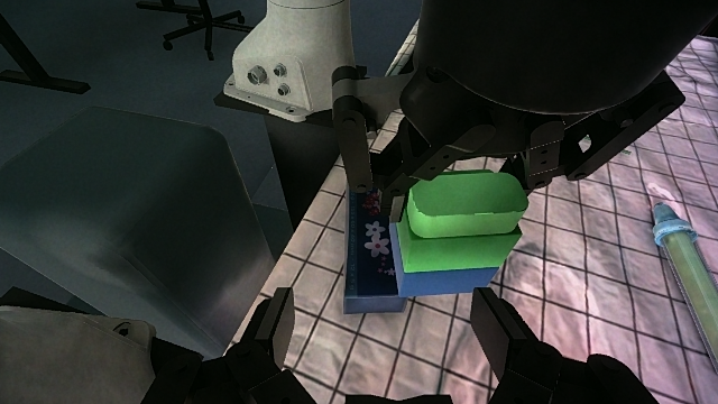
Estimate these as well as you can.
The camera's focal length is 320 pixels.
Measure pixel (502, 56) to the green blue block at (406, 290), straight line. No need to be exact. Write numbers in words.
seventeen centimetres
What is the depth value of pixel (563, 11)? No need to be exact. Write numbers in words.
seven centimetres
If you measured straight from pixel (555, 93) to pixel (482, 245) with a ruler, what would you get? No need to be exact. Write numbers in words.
eleven centimetres
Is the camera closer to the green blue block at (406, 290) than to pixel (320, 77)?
yes
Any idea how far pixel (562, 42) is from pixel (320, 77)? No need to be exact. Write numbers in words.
forty-two centimetres
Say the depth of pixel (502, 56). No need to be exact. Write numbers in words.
eight centimetres
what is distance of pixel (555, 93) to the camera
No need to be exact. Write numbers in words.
eight centimetres
